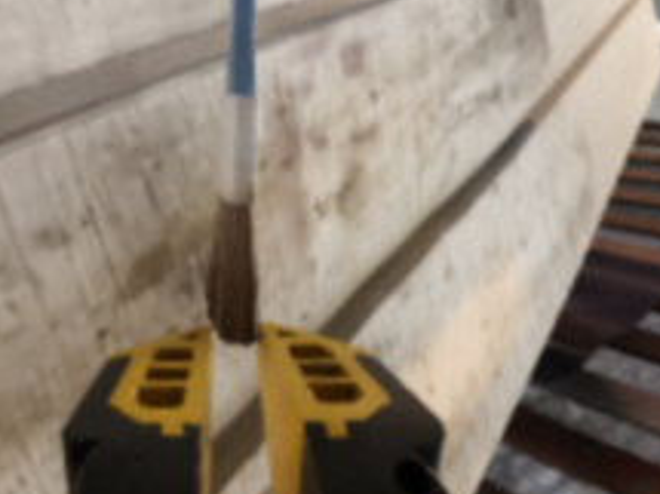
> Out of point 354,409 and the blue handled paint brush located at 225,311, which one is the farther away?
The blue handled paint brush located at 225,311.
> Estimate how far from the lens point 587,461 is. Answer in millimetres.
~601 millimetres.
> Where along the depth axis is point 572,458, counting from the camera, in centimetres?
~60.3 centimetres.
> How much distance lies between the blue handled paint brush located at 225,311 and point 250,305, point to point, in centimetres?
~0.8 centimetres.
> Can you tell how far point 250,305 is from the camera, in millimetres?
~151 millimetres.
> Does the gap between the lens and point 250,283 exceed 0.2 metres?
No.
